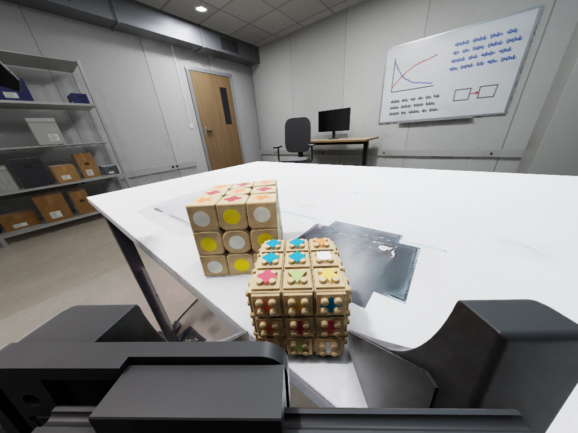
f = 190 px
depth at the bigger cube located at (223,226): 19.7 cm
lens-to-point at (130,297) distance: 123.4 cm
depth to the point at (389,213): 35.0 cm
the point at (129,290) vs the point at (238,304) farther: the point at (129,290)
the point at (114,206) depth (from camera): 50.8 cm
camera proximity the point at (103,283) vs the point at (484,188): the point at (484,188)
